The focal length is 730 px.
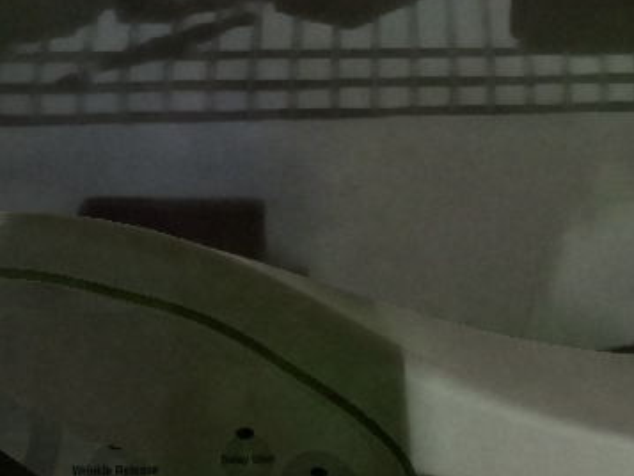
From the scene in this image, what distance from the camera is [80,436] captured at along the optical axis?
10.72 inches

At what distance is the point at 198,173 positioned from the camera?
0.562 metres

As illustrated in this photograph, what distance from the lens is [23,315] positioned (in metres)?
0.283

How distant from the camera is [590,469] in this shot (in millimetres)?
278

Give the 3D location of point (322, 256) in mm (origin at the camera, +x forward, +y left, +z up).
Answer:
(590, -5, -15)

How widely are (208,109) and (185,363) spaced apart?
1.010 ft

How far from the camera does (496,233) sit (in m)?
0.600

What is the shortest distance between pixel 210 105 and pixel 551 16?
27.2 cm

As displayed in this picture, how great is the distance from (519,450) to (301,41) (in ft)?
1.188

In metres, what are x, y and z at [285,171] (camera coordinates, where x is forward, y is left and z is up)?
(0.569, 0.024, 0.052)

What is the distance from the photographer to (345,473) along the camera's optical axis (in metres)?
0.274

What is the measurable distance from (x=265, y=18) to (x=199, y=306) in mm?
315

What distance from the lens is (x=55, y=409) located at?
274 millimetres

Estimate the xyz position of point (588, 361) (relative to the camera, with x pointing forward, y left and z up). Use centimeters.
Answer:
(35.8, -13.6, -6.1)

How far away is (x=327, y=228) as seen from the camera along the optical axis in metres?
0.584

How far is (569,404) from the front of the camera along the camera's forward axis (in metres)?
0.299

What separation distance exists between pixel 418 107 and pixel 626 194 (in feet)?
0.641
